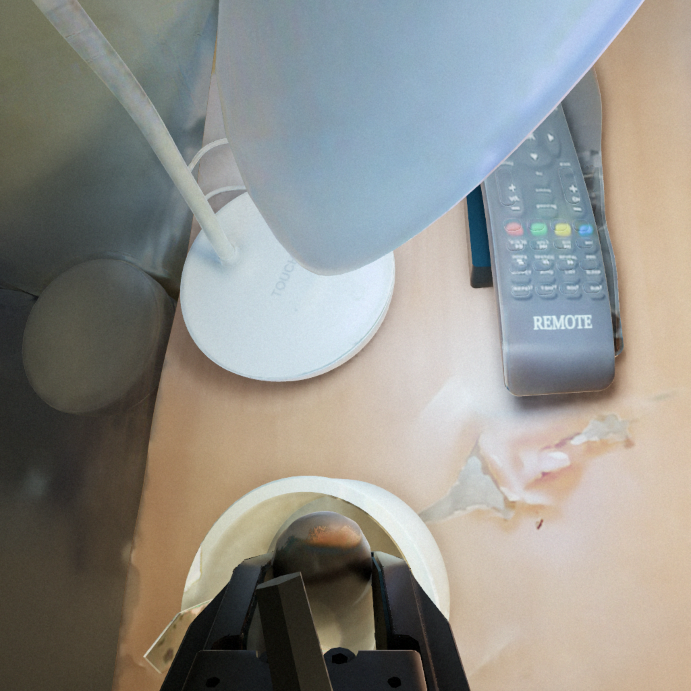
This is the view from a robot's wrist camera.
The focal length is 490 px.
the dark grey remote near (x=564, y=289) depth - 21.5cm
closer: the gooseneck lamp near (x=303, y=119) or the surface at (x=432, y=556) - the gooseneck lamp near (x=303, y=119)
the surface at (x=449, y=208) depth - 5.3cm
